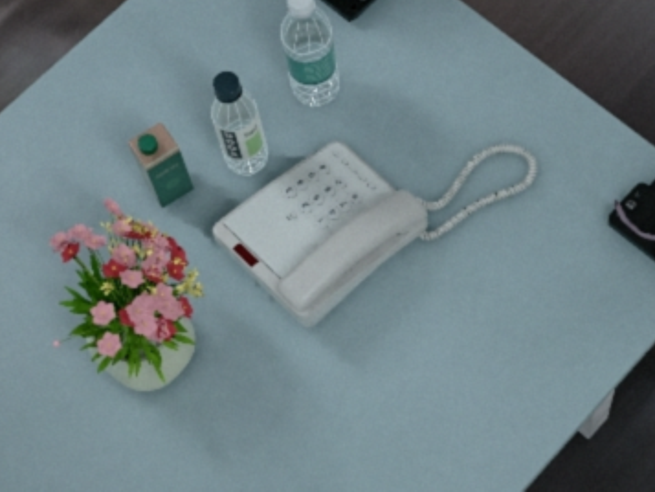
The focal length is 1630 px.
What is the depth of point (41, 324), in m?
1.945
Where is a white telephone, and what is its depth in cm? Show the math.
Position in the image: (375, 230)
Opposite edges: (337, 231), (359, 260)
Size in the image = sqrt((359 - 337)**2 + (260 - 231)**2) = 36 px
Actual size ~ 4.2 cm
Depth = focal length * actual size / size in the image = 1630 * 4.2 / 36 = 190.2 cm
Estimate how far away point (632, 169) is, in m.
2.009
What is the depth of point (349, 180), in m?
1.980
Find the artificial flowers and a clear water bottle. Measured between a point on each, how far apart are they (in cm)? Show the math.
Artificial flowers: pixel (133, 298), depth ~ 183.4 cm
Clear water bottle: pixel (307, 55), depth ~ 193.6 cm
Gap in the image plane ~ 33.7 cm
Depth gap = 193.6 - 183.4 = 10.2 cm
Total distance = sqrt(gap in the image plane**2 + depth gap**2) = sqrt(33.7**2 + 10.2**2) = 35.2 cm
